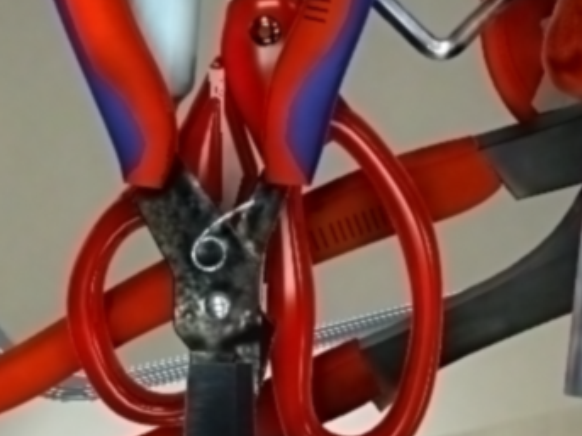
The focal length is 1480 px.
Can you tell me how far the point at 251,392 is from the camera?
0.154 m

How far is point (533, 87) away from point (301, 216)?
0.055 m

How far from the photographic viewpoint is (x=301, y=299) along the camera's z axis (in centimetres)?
28.2

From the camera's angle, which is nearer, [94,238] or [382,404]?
[94,238]

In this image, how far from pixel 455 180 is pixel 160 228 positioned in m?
0.059

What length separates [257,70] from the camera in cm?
27.5

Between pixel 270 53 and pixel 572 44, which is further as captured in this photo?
pixel 270 53

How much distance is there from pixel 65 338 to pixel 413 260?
0.238ft

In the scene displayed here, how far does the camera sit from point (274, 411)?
11.89 inches

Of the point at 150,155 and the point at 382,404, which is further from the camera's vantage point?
the point at 382,404

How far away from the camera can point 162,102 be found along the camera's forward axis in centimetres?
26.6

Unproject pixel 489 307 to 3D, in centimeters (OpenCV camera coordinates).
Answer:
(4.0, 1.8, 29.9)

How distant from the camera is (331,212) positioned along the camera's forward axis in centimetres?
28.8

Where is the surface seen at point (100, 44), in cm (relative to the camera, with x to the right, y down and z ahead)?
(-3.4, -3.1, 26.5)

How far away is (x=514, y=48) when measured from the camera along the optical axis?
0.293 metres

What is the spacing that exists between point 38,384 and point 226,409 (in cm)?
15.7

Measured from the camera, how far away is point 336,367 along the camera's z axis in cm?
30.0
